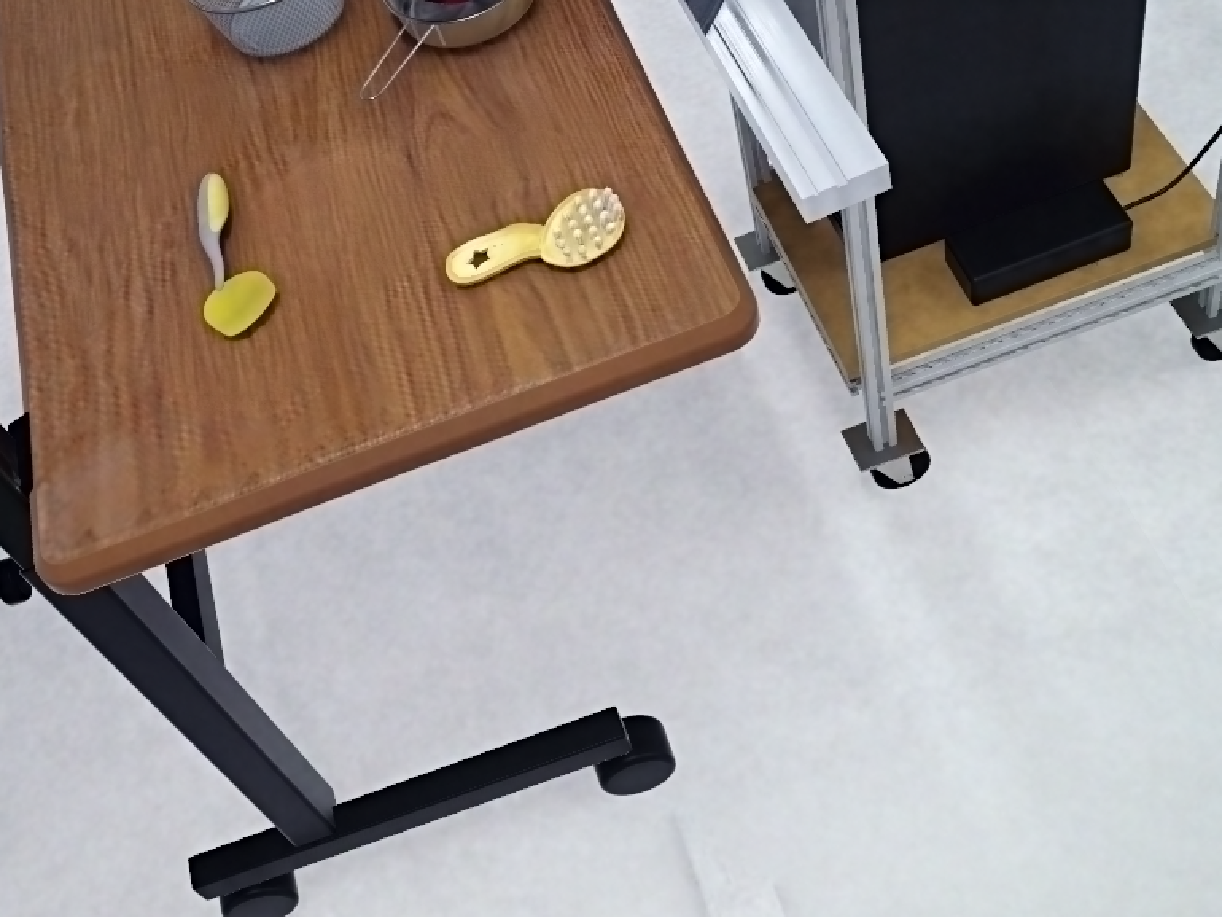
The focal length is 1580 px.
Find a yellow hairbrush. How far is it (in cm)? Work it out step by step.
Location: (594, 228)
Opposite edges: (456, 284), (623, 208)
Apparent size = sqrt((623 - 456)^2 + (284 - 208)^2) = 183 px
Physical size: about 10.1 cm
Depth = focal length * physical size / apparent size = 1580 * 10.1 / 183 = 87.2 cm
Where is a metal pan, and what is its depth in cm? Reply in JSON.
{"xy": [495, 19], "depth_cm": 98.3}
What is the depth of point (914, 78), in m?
1.22
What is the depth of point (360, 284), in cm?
91.2
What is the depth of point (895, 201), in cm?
132.9
